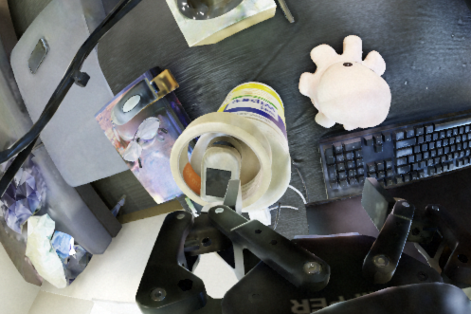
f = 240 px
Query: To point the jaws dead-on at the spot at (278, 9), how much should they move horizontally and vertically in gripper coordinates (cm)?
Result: Left: 0.3cm / up: 19.4cm
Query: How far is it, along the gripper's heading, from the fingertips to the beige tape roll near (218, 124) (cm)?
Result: 3.4cm
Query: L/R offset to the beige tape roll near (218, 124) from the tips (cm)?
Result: Left: 6.4cm
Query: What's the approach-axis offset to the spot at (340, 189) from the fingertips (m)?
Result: 0.269m
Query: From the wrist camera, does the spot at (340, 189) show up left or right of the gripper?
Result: Right
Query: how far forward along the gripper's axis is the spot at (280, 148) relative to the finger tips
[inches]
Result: 2.6in
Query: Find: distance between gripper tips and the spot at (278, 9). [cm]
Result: 31.1cm
